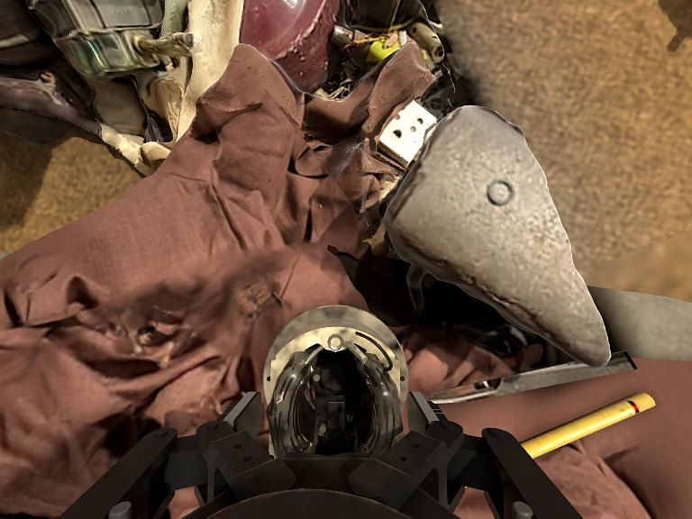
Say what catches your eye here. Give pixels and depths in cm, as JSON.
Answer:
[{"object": "white switch plate", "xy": [414, 119], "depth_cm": 27.8}, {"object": "maroon rounded casing", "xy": [274, 25], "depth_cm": 26.7}, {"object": "motor stator", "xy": [377, 367], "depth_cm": 15.8}, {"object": "grey tapered block", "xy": [487, 244], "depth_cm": 14.8}, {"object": "yellow rod", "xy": [596, 423], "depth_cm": 20.7}]

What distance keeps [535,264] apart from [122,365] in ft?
0.98

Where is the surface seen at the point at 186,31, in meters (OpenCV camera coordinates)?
(-0.132, -0.190, 0.234)

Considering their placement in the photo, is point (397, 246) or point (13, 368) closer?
point (397, 246)

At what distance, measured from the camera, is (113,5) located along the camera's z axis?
0.23 metres

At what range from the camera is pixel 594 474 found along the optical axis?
212 millimetres

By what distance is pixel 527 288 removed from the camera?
149mm

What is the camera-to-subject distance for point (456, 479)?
0.11 metres

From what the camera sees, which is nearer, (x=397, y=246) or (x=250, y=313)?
(x=397, y=246)

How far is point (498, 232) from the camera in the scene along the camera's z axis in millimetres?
147

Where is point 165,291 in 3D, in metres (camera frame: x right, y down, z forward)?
(-0.146, 0.026, 0.227)

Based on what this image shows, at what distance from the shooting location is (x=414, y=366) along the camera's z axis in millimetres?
226

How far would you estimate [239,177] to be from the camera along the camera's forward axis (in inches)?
9.46

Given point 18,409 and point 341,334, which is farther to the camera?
point 18,409

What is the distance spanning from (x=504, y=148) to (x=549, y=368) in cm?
17.6

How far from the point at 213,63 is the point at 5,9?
0.650 ft

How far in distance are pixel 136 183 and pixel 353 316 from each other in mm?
218

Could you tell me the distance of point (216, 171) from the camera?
0.783 feet
